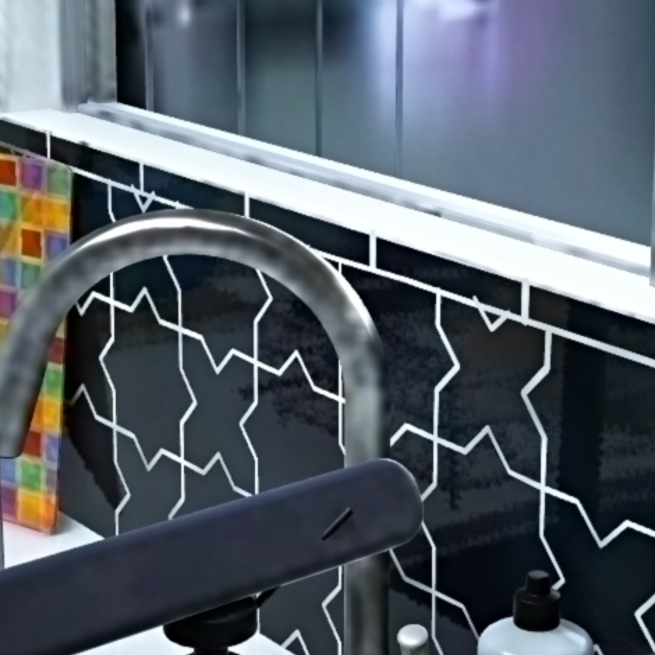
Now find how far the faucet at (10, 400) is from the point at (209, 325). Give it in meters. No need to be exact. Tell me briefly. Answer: Roughly 0.3 m.
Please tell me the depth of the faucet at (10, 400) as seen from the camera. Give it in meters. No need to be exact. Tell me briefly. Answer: Its depth is about 1.3 m.
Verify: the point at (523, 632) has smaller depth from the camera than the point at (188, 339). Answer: yep
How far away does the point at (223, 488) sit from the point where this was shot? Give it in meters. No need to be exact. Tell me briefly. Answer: About 1.6 m.
